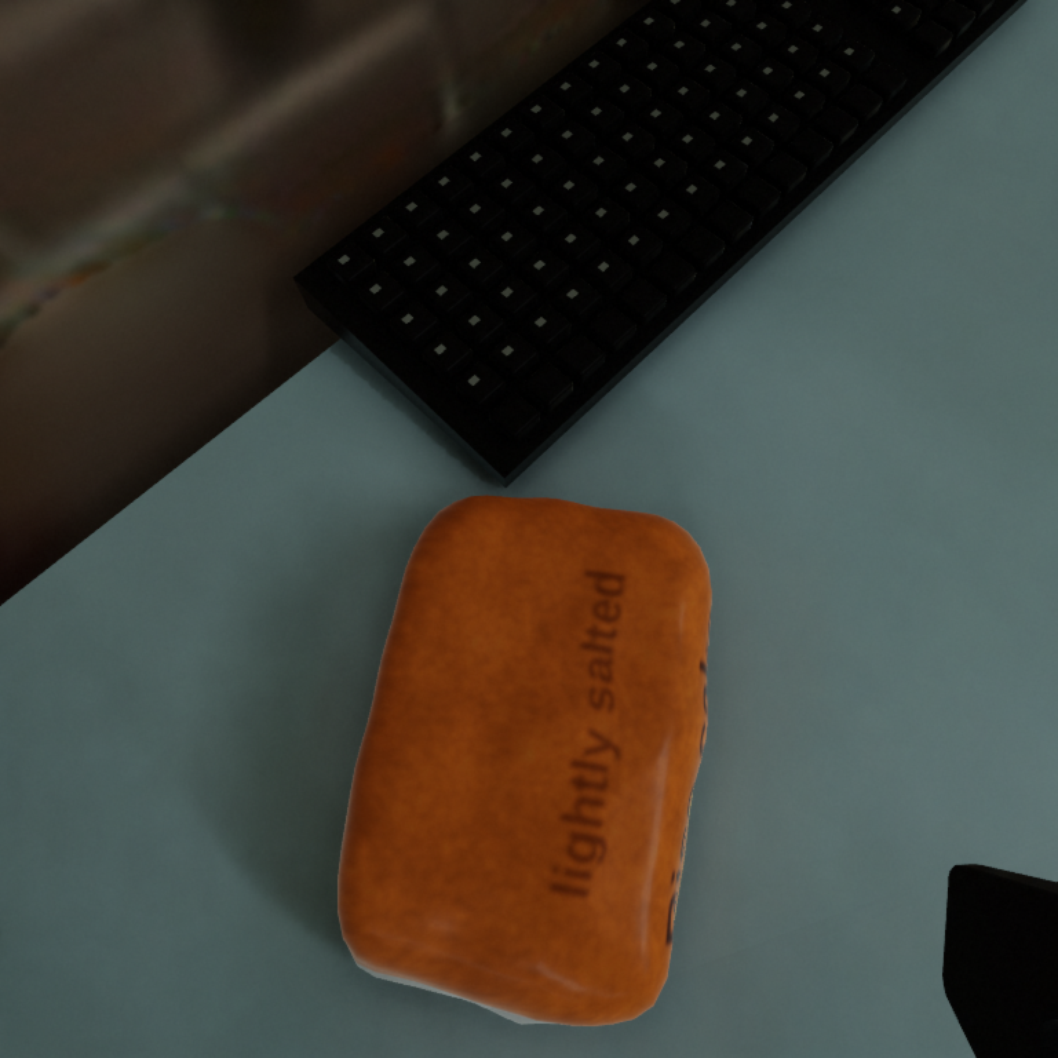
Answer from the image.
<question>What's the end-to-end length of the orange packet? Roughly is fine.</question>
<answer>14 cm</answer>
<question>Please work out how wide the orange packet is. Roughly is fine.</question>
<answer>9 cm</answer>
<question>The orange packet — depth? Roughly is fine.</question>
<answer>21 cm</answer>
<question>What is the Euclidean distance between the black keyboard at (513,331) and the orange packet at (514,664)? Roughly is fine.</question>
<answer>16 cm</answer>
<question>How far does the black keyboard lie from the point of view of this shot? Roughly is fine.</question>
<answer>31 cm</answer>
